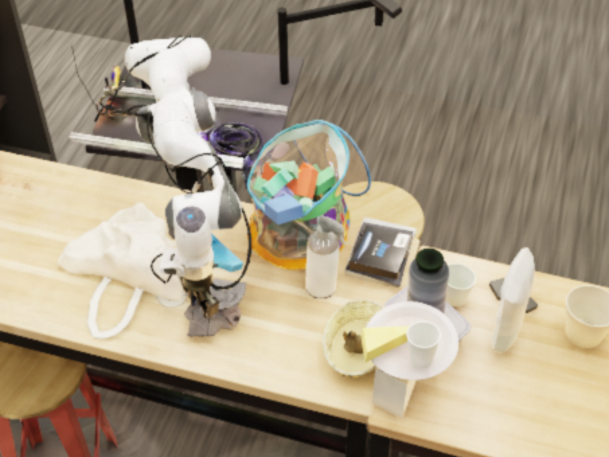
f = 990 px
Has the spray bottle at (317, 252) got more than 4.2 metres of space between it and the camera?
No.
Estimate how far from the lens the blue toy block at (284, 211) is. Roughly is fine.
2.5 metres.
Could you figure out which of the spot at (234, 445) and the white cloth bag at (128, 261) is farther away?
The spot at (234, 445).
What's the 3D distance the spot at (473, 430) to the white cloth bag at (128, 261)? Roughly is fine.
1.0 metres.
